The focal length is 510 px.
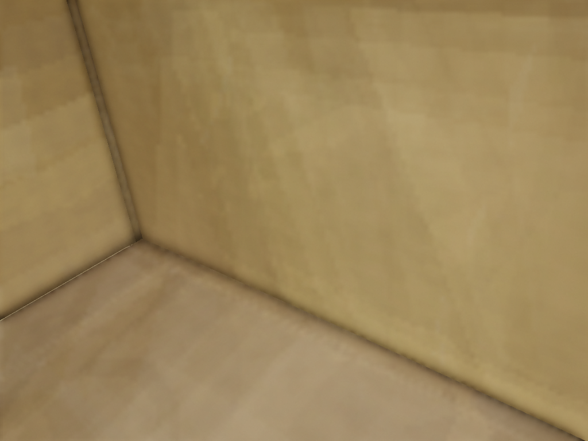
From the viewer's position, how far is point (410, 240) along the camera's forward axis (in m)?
0.093

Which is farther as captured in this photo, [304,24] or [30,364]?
[30,364]

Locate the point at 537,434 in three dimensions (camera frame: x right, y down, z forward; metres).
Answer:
(0.043, 0.038, 0.090)

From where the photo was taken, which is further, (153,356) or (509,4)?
(153,356)

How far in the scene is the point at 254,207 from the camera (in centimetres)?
11.7

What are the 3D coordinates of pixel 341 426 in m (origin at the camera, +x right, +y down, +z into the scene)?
(0.009, 0.038, 0.095)

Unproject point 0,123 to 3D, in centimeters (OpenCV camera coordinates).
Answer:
(-6.7, -2.2, 11.7)

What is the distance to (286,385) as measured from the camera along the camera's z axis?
0.342 feet

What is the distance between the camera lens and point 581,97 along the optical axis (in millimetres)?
65

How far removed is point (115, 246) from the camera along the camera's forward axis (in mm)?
153

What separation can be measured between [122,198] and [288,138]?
0.233ft

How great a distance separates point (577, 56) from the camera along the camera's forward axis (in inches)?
2.49

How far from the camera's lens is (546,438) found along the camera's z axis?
8.9 centimetres

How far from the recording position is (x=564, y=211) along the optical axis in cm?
7.3

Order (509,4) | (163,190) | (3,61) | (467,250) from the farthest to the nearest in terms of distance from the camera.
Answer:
(163,190), (3,61), (467,250), (509,4)

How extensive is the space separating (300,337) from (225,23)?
68 millimetres

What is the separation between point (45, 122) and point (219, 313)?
0.063m

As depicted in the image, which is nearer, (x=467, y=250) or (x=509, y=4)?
(x=509, y=4)

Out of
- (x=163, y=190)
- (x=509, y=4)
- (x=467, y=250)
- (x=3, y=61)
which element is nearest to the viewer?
(x=509, y=4)

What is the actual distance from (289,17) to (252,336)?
0.069m

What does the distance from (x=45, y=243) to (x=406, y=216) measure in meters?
0.096

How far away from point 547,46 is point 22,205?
118mm

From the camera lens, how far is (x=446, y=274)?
9.1 cm
